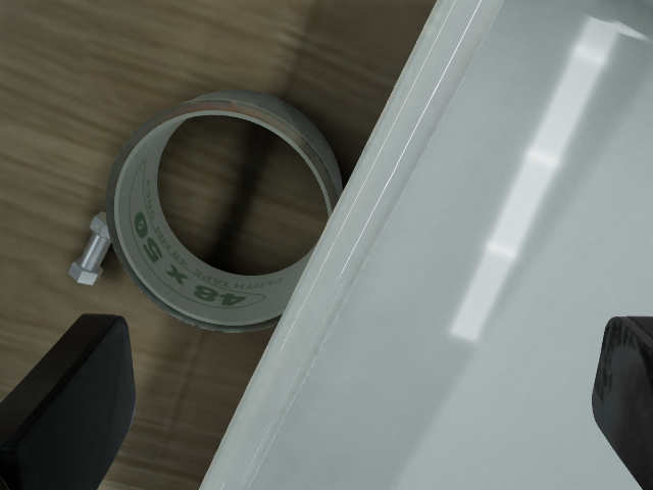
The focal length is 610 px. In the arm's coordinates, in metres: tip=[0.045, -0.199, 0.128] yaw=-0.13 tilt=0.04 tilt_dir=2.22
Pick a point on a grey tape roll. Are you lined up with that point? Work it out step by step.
Grey tape roll: pixel (138, 205)
Where the gripper would land: (356, 244)
Offset right in the image ≈ -0.084 m
Offset up in the image ≈ -0.008 m, after correcting for the viewing angle (in raw pixels, the point is above the landing spot)
Image right, in the arm's axes = (cos(yaw), sin(yaw)) = (cos(-0.13), sin(-0.13)) = (0.992, -0.130)
Image up, in the arm's axes = (-sin(yaw), cos(yaw)) = (0.130, 0.992)
Move = offset right · image right + offset up · image up = -0.084 · (0.992, -0.130) + (-0.008) · (0.130, 0.992) = (-0.084, 0.003) m
New position = tip + move = (0.045, -0.199) + (-0.084, 0.003) = (-0.039, -0.196) m
Distance to move = √((-0.084)² + 0.003²) = 0.084 m
Lined up (within 0.02 m)? 0.084 ≥ 0.02, so no
